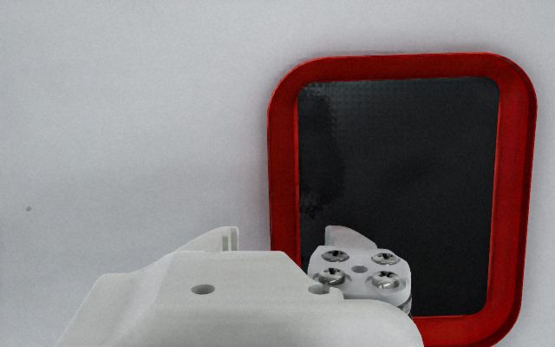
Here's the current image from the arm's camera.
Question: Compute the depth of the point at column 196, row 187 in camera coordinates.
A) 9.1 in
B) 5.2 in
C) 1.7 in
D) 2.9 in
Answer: A)

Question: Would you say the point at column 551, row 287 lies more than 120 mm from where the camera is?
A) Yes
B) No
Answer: A)

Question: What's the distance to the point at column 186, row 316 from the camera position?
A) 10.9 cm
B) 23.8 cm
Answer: A)

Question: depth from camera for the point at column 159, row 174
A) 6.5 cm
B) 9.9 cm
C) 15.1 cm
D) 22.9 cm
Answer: D)

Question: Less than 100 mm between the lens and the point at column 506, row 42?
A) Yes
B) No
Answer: B)

